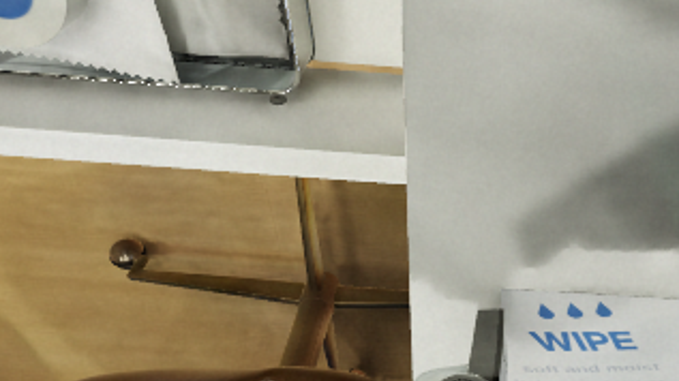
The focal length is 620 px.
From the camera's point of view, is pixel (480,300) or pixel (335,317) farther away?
Pixel (335,317).
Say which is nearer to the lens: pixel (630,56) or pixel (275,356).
Pixel (630,56).
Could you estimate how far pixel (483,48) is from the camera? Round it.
About 12 centimetres.
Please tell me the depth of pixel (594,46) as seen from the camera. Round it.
About 12 centimetres.
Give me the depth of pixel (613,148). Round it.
About 13 centimetres.
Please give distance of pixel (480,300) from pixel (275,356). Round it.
About 131 centimetres.
